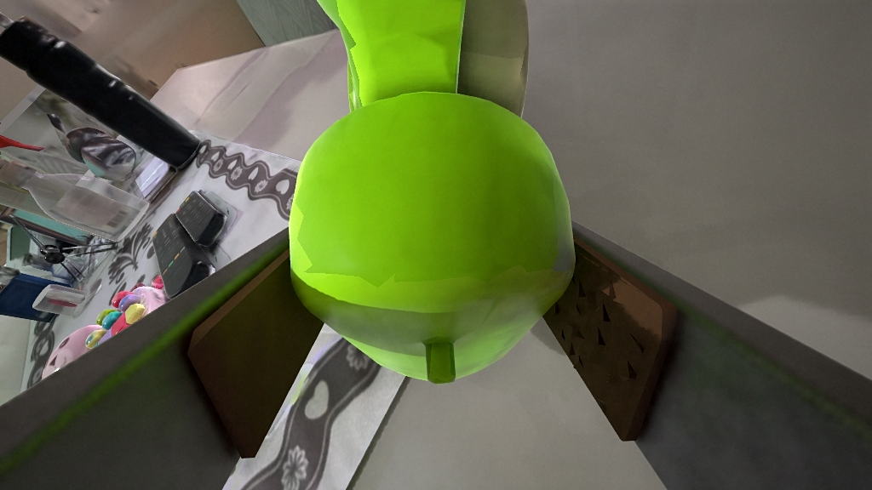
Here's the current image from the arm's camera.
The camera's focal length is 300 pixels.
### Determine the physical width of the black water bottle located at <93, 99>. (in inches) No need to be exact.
About 3 inches

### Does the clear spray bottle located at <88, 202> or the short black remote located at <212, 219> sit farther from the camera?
The clear spray bottle

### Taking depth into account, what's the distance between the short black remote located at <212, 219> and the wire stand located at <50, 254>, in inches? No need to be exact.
About 13 inches

